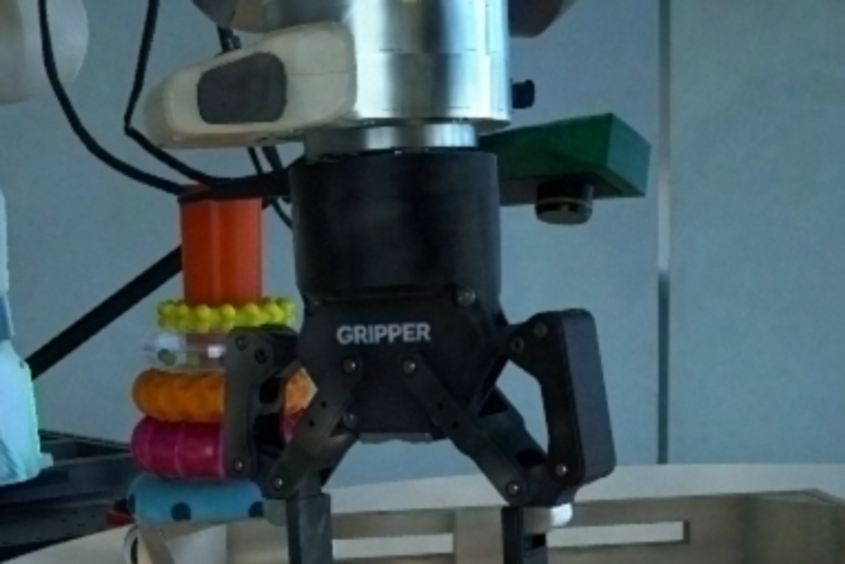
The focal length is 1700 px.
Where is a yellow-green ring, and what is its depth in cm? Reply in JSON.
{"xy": [191, 316], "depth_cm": 81.5}
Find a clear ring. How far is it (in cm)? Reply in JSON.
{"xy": [205, 358], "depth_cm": 80.4}
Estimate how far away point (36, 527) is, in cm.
122.6
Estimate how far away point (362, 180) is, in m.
0.583
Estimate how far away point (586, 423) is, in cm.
57.7
